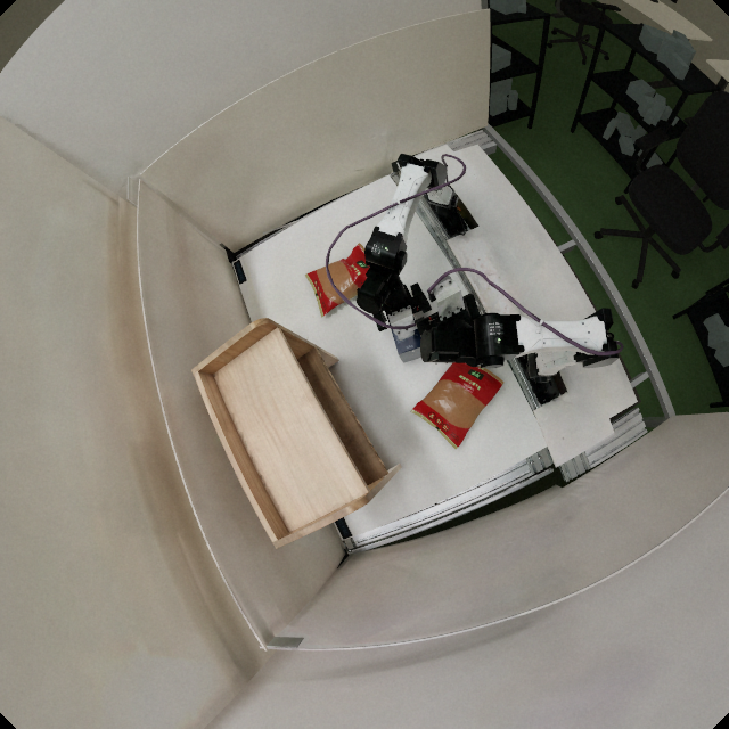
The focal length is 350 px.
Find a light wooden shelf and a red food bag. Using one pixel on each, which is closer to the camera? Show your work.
Light wooden shelf: pixel (334, 474), depth ≈ 61.9 cm
Red food bag: pixel (459, 401), depth ≈ 94.8 cm
Depths: 61.9 < 94.8
Closer to the camera: light wooden shelf
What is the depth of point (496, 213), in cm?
106.2
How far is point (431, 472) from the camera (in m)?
0.991
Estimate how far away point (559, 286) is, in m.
0.976
